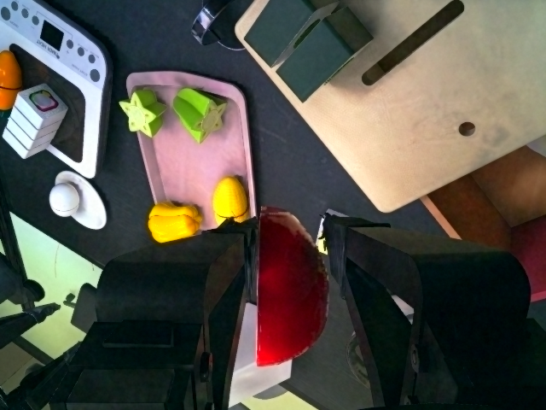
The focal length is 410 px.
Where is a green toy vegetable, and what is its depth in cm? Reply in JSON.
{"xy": [195, 108], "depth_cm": 39.5}
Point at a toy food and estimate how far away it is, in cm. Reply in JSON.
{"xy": [297, 307], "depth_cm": 13.0}
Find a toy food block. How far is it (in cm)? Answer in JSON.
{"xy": [322, 61], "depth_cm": 19.4}
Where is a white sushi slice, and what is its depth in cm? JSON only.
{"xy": [20, 134], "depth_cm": 48.3}
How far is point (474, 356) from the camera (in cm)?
6.3
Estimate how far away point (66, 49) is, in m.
0.436
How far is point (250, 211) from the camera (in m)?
0.465
